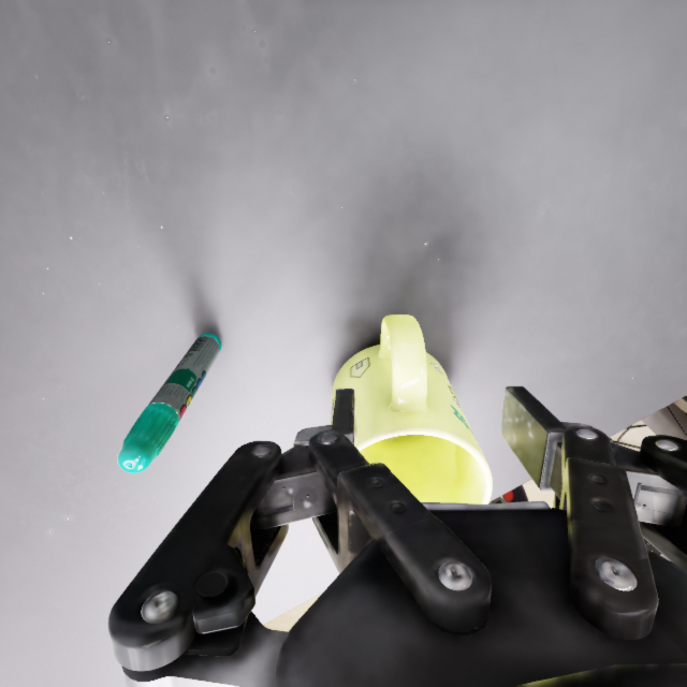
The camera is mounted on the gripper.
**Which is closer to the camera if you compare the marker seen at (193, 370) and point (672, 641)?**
point (672, 641)

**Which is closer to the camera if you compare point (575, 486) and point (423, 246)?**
point (575, 486)

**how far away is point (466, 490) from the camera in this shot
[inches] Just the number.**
9.3

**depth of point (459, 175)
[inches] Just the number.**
9.3

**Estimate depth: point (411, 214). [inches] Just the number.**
9.6

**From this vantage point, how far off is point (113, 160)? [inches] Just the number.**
9.1

